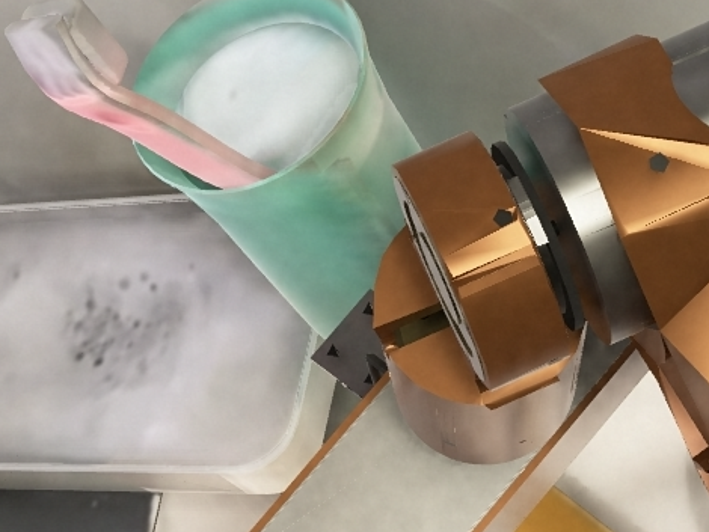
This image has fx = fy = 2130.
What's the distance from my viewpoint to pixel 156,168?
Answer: 25.3 inches
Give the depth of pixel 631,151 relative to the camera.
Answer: 14.8 inches
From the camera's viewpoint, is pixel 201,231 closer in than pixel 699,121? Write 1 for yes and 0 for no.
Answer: 0
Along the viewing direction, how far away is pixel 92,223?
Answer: 32.8 inches
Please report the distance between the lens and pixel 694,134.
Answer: 14.8 inches
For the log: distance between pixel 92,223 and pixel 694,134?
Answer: 19.1 inches
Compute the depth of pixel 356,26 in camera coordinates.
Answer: 25.2 inches
